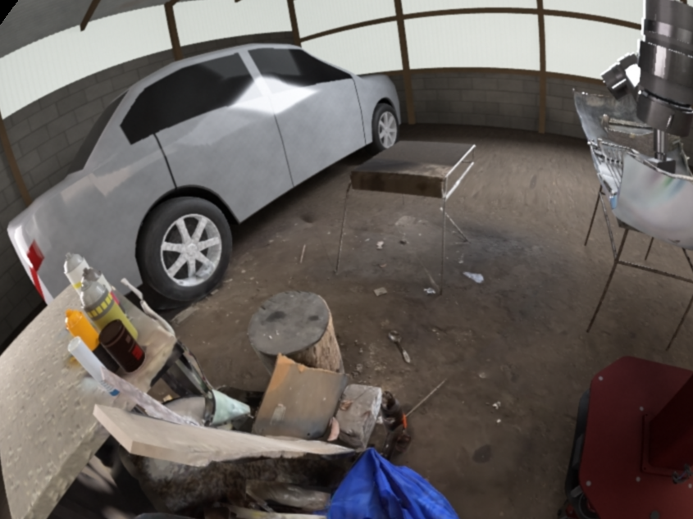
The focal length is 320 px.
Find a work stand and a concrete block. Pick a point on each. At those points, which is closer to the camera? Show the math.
Work stand: at (426, 178), depth ≈ 136.8 cm
Concrete block: at (357, 418), depth ≈ 98.2 cm
Depths: 98.2 < 136.8
Closer: concrete block
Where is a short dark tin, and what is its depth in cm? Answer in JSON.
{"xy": [124, 339], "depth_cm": 42.2}
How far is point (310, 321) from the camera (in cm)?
102.4
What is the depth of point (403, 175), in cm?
141.2
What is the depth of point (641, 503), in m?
0.436
